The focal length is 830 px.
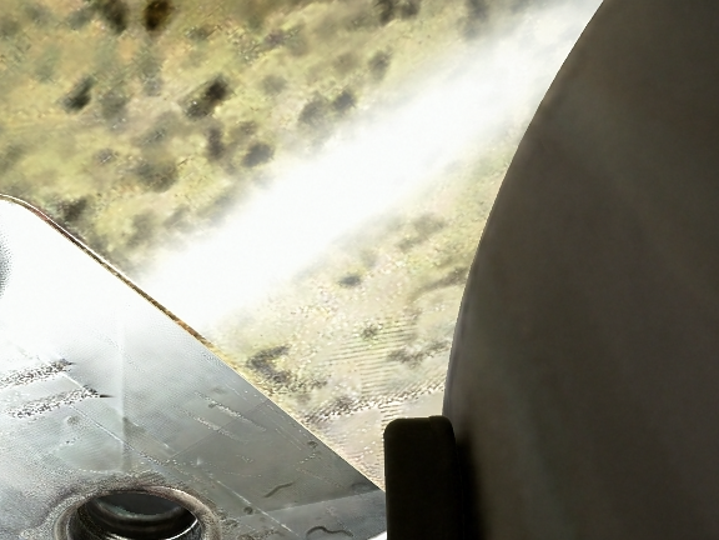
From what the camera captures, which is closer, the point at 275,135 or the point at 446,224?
the point at 275,135

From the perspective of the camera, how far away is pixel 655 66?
2.84 inches

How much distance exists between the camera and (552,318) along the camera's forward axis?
0.245 ft

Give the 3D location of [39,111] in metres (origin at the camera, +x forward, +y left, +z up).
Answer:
(0.203, 0.077, 0.038)

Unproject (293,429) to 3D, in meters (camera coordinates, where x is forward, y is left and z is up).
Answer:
(0.508, 0.040, -0.097)

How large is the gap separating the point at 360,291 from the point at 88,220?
3.05 inches

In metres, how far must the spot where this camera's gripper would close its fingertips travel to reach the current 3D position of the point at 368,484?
0.457

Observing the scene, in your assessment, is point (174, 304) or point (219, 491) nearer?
point (174, 304)

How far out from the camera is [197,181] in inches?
8.59

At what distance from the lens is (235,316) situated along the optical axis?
24.7 centimetres

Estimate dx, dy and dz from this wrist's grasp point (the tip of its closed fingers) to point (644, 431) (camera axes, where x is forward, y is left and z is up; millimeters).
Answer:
(-48, -6, 14)

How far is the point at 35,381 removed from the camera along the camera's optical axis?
0.468 metres

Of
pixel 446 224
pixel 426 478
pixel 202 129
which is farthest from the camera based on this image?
pixel 446 224

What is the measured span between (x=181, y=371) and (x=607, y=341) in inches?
16.81

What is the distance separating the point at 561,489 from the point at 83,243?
7.38 inches

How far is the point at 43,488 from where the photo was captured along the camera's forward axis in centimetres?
52.9

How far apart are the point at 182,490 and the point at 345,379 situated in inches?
12.39

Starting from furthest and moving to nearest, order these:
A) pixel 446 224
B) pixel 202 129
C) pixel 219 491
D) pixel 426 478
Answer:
pixel 219 491
pixel 446 224
pixel 202 129
pixel 426 478

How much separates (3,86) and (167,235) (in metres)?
0.055

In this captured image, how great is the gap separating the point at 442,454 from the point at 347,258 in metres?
0.148

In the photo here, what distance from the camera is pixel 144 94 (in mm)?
202

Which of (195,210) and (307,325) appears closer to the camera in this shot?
(195,210)

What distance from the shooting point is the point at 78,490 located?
1.752 ft

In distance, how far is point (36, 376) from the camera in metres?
0.465

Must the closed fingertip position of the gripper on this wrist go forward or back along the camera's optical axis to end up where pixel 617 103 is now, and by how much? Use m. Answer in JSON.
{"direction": "back", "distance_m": 0.028}

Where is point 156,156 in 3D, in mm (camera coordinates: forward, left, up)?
(213, 51, 29)

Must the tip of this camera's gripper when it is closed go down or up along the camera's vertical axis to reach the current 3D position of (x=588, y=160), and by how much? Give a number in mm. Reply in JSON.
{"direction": "up", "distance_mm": 35}
